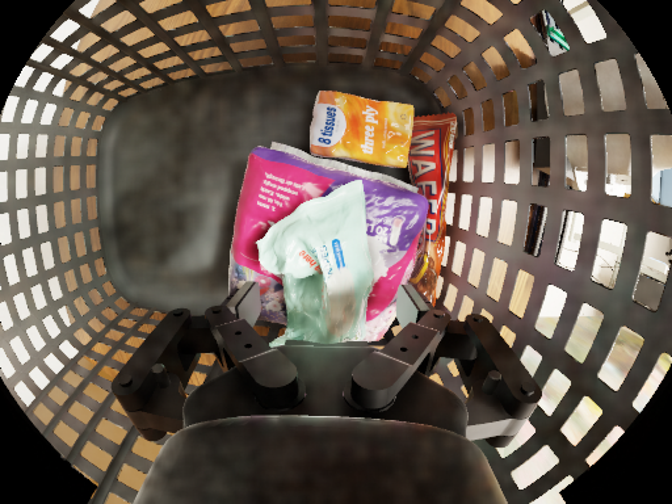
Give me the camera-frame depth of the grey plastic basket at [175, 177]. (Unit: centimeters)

Approx. 20.1 cm.

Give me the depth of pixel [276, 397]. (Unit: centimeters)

Approx. 5.5 cm.

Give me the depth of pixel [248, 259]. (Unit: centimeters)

Approx. 16.1 cm.

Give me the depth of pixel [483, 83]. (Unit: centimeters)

Approx. 20.3 cm.

